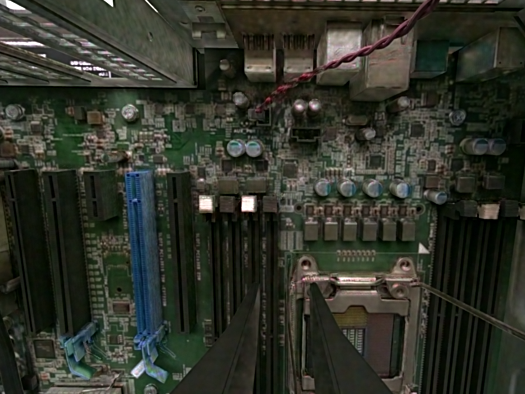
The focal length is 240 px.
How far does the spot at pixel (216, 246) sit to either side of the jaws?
38 mm left.

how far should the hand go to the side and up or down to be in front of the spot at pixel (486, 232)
109 mm right and 19 mm up, then it's aligned.

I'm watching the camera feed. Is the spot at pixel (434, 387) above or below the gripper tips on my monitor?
The spot at pixel (434, 387) appears below the gripper tips in the image.

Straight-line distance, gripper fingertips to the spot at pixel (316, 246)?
I'd put it at 36 mm.

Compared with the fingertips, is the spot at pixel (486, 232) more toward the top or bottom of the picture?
The spot at pixel (486, 232) is nearer the top of the picture than the fingertips.

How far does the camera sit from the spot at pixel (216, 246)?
Approximately 130 mm.

